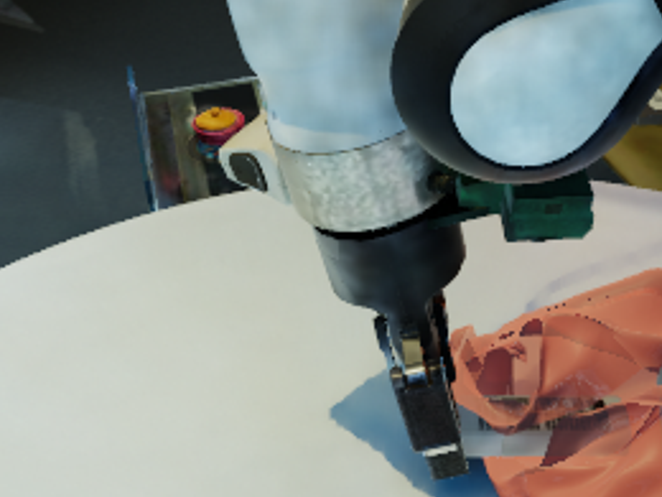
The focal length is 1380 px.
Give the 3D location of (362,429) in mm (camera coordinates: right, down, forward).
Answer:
(20, 112, 850)

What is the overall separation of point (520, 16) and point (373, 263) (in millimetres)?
200

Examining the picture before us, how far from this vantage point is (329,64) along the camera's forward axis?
62.3 cm

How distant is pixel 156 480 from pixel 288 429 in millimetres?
89

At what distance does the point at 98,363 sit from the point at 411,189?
13.69 inches

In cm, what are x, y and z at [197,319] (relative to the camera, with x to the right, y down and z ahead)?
(-9.4, 5.0, 96.1)

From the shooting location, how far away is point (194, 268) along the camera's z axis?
1013 mm

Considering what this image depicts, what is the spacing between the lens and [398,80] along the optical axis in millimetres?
557

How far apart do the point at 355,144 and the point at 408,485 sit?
0.249 m

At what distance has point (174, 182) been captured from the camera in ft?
8.369

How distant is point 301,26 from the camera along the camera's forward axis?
61.4 cm

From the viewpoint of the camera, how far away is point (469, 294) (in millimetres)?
955

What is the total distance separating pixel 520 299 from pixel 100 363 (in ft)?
0.951

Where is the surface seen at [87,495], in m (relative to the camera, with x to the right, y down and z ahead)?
(-0.147, 0.149, 0.825)

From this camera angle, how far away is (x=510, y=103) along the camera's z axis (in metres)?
0.531

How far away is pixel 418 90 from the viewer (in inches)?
21.52

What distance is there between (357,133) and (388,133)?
0.048 feet

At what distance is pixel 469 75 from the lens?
0.529m
